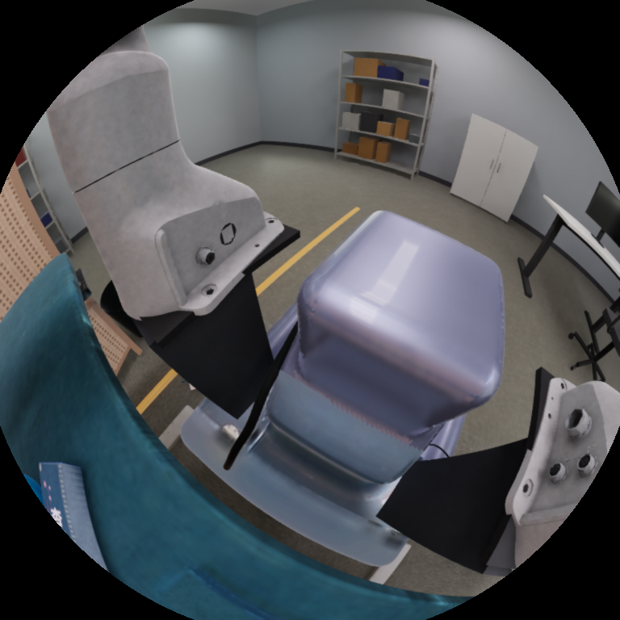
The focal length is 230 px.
* **farther one between pixel (432, 402) and pixel (181, 486):** Pixel (432, 402).
* **pixel (498, 480) range from camera:** 127 mm.
* **pixel (398, 331) distance from lens:** 160 mm.
* **distance from camera to pixel (143, 485):** 100 mm.
* **pixel (475, 500) depth from viewpoint:** 136 mm.
* **depth at pixel (144, 193):** 121 mm.
